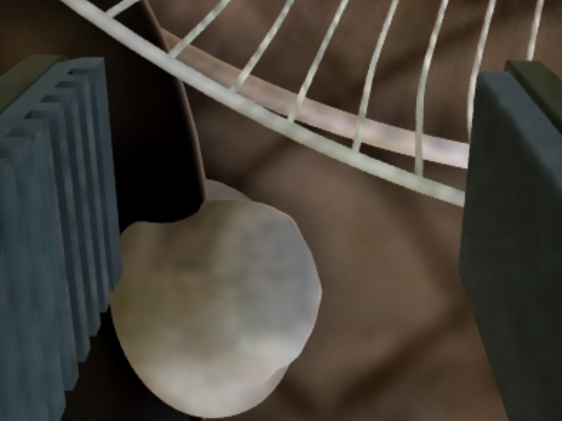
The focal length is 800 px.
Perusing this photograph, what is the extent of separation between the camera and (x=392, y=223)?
18.7 centimetres

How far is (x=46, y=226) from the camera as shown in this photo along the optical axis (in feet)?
0.207

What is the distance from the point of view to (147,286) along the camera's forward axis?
0.502 feet

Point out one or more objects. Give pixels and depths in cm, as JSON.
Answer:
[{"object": "white plastic round cap", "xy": [226, 328], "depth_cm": 14.9}]

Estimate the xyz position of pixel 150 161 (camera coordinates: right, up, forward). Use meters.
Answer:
(-0.025, 0.010, 0.157)

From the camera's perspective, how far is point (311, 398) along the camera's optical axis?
7.75 inches

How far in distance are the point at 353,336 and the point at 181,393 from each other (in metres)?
0.053

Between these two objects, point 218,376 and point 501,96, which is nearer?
point 501,96

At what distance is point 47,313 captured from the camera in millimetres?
63

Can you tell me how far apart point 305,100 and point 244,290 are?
44 millimetres

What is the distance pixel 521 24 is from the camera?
0.176 m

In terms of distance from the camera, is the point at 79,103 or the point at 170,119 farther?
the point at 170,119

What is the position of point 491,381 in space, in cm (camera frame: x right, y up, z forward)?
(5.1, -4.1, 19.4)

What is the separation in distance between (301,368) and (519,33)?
94 mm

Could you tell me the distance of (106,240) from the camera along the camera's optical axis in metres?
0.082

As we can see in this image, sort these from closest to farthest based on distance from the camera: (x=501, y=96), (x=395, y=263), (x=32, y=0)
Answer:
(x=501, y=96)
(x=32, y=0)
(x=395, y=263)

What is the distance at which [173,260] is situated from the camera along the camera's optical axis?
0.153 m
